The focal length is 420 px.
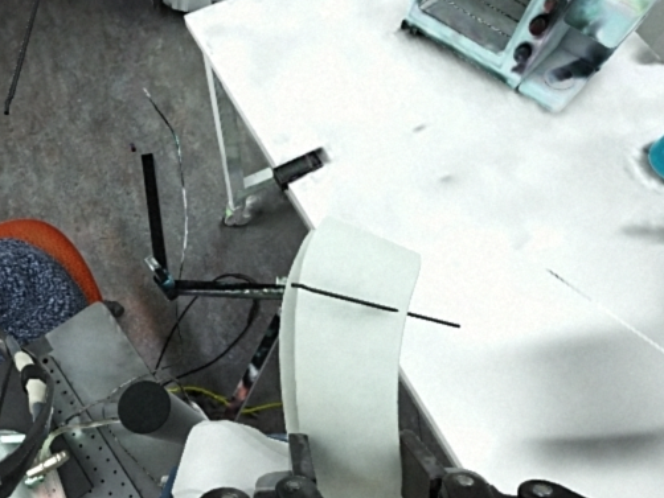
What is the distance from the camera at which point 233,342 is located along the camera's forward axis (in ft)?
4.92

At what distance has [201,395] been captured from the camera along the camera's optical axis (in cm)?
138.4

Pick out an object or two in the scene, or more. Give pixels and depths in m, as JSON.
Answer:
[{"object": "toaster oven", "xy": [513, 27], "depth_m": 1.142}]

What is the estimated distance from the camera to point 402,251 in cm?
18.6

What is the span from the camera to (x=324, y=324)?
0.515 ft

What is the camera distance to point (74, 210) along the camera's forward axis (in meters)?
1.71

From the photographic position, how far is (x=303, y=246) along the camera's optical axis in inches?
7.78

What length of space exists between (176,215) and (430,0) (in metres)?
1.14

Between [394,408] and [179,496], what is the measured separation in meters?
0.11

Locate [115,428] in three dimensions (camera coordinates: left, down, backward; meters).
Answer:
(0.400, 0.332, -0.653)

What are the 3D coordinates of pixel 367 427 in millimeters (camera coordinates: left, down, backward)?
(-11, 68, -147)

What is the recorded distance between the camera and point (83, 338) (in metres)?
0.73

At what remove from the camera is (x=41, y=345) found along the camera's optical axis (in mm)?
711
